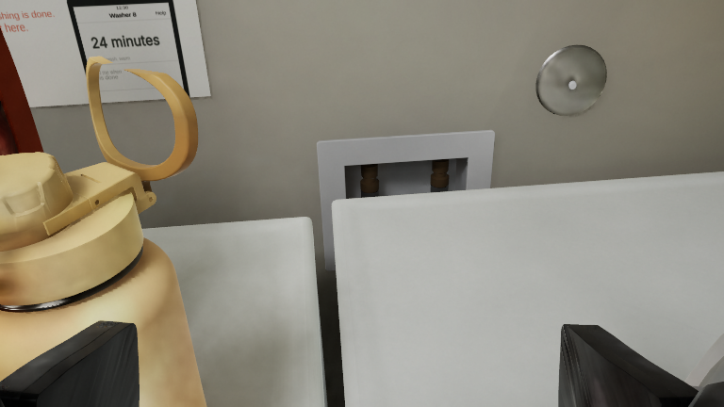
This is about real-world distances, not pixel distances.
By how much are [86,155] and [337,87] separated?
0.376 m

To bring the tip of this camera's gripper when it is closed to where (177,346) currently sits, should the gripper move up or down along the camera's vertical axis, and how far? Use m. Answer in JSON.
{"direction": "down", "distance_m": 0.034}

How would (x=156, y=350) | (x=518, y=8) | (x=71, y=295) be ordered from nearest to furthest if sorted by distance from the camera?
(x=71, y=295) → (x=156, y=350) → (x=518, y=8)

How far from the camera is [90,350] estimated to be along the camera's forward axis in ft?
0.310

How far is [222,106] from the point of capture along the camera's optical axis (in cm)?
80.4

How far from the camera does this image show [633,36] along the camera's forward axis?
0.825 meters

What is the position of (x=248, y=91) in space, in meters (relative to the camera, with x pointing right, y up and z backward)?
(-0.160, 0.158, -0.798)

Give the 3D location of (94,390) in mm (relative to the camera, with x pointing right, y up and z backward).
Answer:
(-45, -31, -95)

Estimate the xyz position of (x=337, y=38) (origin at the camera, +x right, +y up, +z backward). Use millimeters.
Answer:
(-34, 228, -778)

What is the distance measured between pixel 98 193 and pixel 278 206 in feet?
2.135

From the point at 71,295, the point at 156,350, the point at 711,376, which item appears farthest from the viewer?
the point at 156,350

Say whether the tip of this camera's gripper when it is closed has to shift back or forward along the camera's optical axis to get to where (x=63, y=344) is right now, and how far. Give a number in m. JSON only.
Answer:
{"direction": "back", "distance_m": 0.031}

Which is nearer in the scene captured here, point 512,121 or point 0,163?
point 0,163

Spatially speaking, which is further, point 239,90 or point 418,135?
point 418,135

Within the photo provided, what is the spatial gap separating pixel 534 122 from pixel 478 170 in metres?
0.112

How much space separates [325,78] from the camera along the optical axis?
802 millimetres

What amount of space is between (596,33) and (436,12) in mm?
240

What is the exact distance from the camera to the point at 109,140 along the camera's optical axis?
276 mm

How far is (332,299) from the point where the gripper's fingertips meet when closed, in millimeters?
867

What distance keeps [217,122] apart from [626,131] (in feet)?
2.079

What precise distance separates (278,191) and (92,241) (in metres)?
0.656

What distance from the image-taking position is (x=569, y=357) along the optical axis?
110 millimetres

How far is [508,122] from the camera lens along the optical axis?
866 millimetres

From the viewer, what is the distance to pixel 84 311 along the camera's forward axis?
226 millimetres

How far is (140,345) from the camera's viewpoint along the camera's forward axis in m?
0.240

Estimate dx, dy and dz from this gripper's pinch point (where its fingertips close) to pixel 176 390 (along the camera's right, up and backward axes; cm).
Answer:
(-8.6, -5.6, -14.1)

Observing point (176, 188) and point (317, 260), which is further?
point (317, 260)
